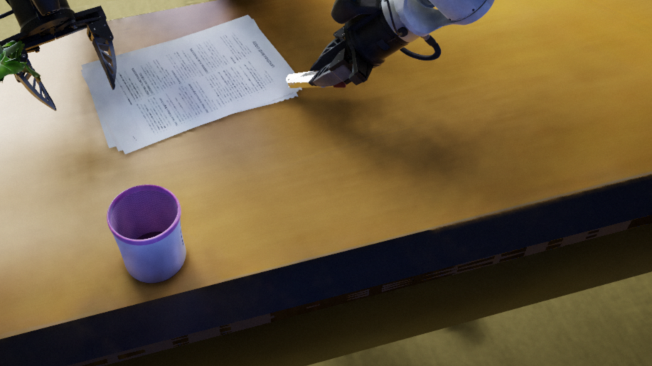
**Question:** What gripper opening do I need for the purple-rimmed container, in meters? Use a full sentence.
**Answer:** For the purple-rimmed container, the width is 0.081 meters.

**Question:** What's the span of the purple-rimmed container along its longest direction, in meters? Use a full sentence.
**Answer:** Measured end to end, the purple-rimmed container is approximately 0.126 meters.

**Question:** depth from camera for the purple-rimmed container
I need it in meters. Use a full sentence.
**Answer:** Along the camera's viewing axis, the purple-rimmed container is 0.991 meters out.

